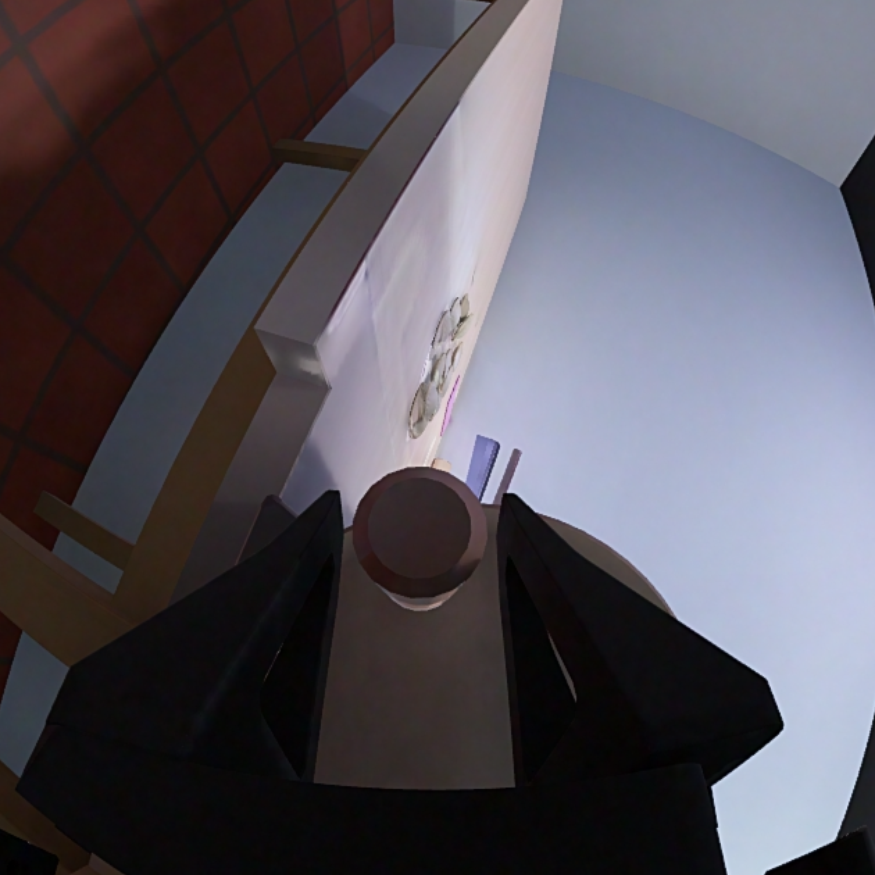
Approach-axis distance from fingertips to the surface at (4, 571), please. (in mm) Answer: It's 67 mm.
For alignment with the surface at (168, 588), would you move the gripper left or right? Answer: The surface at (168, 588)? left.
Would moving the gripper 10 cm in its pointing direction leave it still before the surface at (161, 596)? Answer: no
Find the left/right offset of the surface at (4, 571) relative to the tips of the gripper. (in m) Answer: Just about 0.283 m to the left.
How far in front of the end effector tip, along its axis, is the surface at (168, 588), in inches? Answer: Approximately 3.3 in.
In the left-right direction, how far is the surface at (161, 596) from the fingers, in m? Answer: Roughly 0.156 m to the left for the surface at (161, 596).
